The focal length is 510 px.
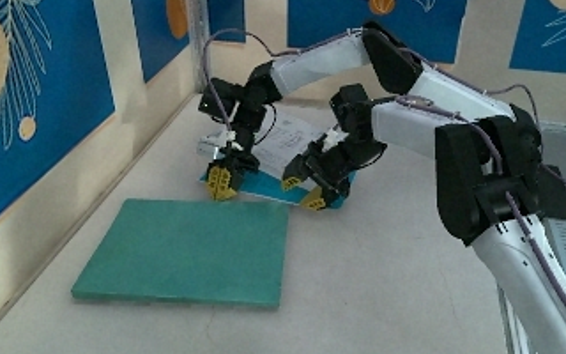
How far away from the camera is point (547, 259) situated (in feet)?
1.69

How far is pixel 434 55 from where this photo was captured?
1.20 metres

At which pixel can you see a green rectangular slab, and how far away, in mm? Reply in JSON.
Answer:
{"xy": [207, 273], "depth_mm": 800}

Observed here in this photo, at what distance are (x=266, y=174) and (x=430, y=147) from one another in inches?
18.97

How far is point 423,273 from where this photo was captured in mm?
818

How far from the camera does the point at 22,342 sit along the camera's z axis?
723 millimetres

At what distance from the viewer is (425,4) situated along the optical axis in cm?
114.0

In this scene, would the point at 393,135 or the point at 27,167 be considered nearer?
the point at 393,135

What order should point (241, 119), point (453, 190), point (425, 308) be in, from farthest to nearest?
point (241, 119)
point (425, 308)
point (453, 190)

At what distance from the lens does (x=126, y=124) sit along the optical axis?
105.0 cm

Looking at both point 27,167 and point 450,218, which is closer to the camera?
point 450,218

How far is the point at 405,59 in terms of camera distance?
2.770 feet

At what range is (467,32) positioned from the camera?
1.15 m

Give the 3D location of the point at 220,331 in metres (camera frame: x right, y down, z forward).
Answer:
(-0.088, 0.218, 0.732)

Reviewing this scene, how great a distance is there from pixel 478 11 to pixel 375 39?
44.2 centimetres

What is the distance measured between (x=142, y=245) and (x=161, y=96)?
1.487 feet

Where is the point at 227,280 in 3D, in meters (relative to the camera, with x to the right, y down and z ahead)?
(-0.084, 0.157, 0.788)

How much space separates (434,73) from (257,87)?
315 mm
